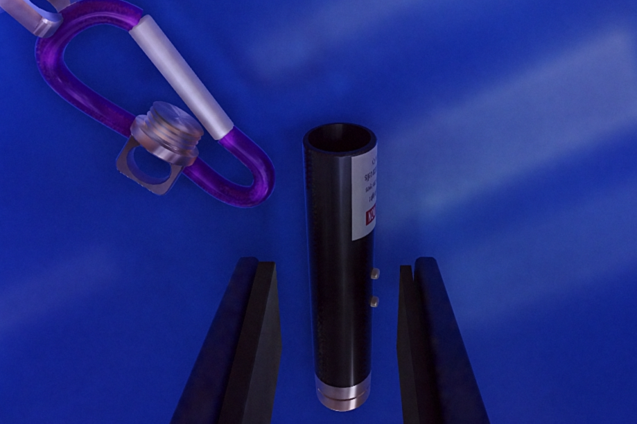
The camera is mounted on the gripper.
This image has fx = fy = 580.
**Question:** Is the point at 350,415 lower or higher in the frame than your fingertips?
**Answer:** In the frame, the point at 350,415 appears lower than the fingertips.

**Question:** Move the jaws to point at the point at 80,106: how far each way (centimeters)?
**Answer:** Translate 4.4 cm left and 3.8 cm up.

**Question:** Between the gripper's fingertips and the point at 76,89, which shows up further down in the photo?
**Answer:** The gripper's fingertips are further down in the photo.

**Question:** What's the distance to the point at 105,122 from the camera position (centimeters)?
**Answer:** Looks like 10.3 cm.

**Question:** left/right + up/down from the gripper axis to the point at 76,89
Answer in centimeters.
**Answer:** You'd move 4.4 cm left and 4.1 cm up.

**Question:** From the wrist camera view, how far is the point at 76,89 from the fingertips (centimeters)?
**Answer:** Looks like 6.1 cm.

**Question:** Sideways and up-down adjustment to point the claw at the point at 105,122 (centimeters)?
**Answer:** Shift it 4.1 cm left and 3.5 cm up.

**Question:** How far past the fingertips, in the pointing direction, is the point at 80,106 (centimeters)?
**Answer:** 0.7 cm.

